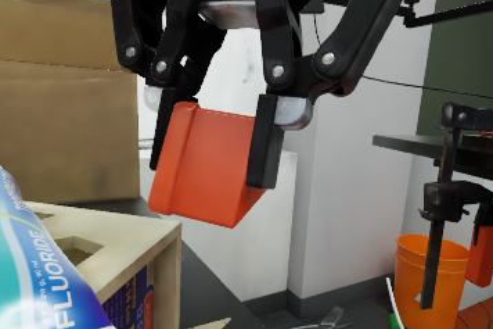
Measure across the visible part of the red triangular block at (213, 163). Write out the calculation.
Physical size ≈ 4.5 cm
Edge pixels: (200, 220), (226, 112)
Size in pixels = √((226 - 200)² + (220 - 112)²) = 111 px
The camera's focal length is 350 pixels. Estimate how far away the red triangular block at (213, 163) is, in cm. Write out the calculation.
Distance = focal length · physical size / size in pixels = 350 · 4.5 / 111 = 14.2 cm
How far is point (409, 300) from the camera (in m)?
1.555
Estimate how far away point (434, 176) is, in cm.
183.6
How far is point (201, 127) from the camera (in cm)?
14.6
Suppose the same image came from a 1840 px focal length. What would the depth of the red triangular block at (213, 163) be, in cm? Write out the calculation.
Distance = focal length · physical size / size in pixels = 1840 · 4.5 / 111 = 74.6 cm
